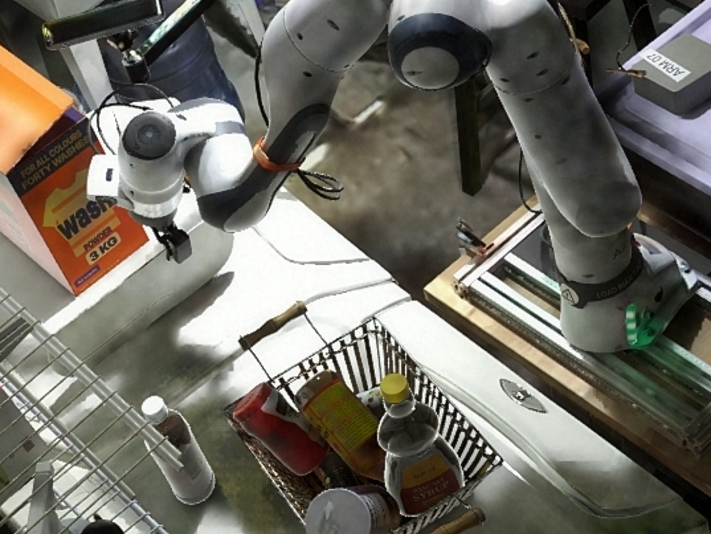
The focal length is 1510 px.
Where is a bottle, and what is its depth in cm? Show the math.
Location: (411, 451)
Opposite edges: (385, 464), (442, 436)
Span in pixels = sqrt((442 - 385)^2 + (464 - 436)^2) = 64 px
Physical span: about 8.0 cm
Distance from the camera = focal length * physical span / span in pixels = 1510 * 8.0 / 64 = 188.8 cm
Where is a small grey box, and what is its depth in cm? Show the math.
Location: (685, 72)
Opposite edges: (665, 45), (701, 103)
Span in pixels = sqrt((701 - 665)^2 + (103 - 45)^2) = 68 px
Physical span: about 11.3 cm
Distance from the camera = focal length * physical span / span in pixels = 1510 * 11.3 / 68 = 250.9 cm
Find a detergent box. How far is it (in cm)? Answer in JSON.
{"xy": [39, 198], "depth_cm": 225.4}
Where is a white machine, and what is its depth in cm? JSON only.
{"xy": [609, 480], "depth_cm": 202.9}
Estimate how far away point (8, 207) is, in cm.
233.8
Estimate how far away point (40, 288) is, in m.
2.42
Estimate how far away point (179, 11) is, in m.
2.24
